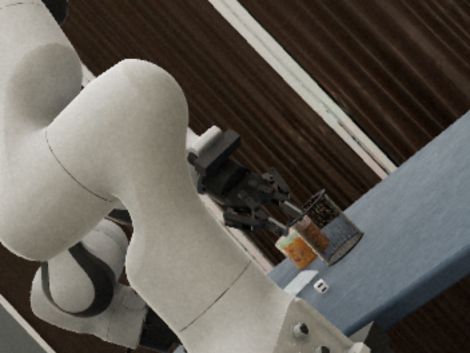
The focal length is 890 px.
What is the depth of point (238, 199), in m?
1.475
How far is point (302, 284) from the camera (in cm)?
149.8
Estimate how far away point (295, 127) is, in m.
2.021
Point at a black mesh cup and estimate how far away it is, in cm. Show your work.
Position in the image: (329, 234)
Opposite edges: (309, 245), (343, 212)
Size in pixels = √((343 - 309)² + (245 - 212)²) = 47 px
Real size ≈ 7.8 cm
Depth = focal length × real size / size in pixels = 890 × 7.8 / 47 = 147.7 cm
